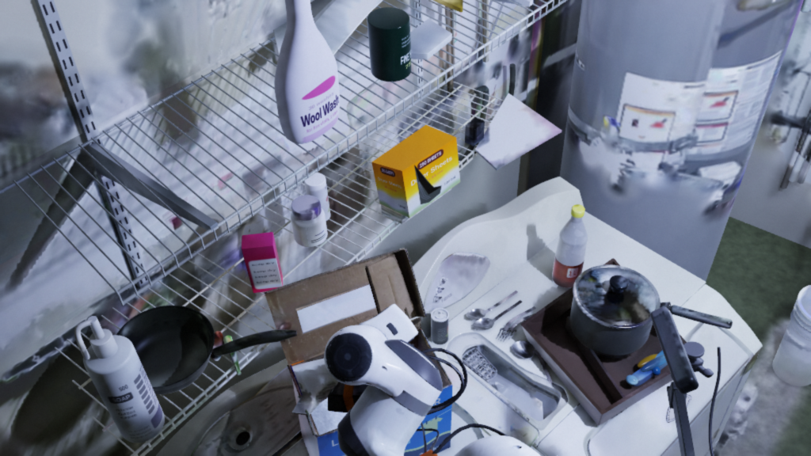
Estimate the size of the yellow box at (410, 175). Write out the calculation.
Physical span: about 21.7 cm
Endpoints: (378, 198), (456, 144)
Apparent span = sqrt((456 - 378)^2 + (198 - 144)^2) = 95 px
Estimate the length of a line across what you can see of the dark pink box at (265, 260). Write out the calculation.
Physical span: about 6.8 cm
Endpoints: (245, 265), (278, 258)
Apparent span = sqrt((278 - 245)^2 + (265 - 258)^2) = 34 px
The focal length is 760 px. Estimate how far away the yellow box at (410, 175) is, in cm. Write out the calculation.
Distance from the camera = focal length * physical span / apparent span = 760 * 21.7 / 95 = 173.6 cm
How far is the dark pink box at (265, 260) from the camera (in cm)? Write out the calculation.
Distance from the camera = focal length * physical span / apparent span = 760 * 6.8 / 34 = 152.0 cm
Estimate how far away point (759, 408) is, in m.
2.79
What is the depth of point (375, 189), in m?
2.16
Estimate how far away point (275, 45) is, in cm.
162.1
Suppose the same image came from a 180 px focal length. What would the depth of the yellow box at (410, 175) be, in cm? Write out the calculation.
Distance from the camera = focal length * physical span / apparent span = 180 * 21.7 / 95 = 41.1 cm
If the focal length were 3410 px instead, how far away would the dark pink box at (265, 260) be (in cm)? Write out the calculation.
Distance from the camera = focal length * physical span / apparent span = 3410 * 6.8 / 34 = 682.0 cm
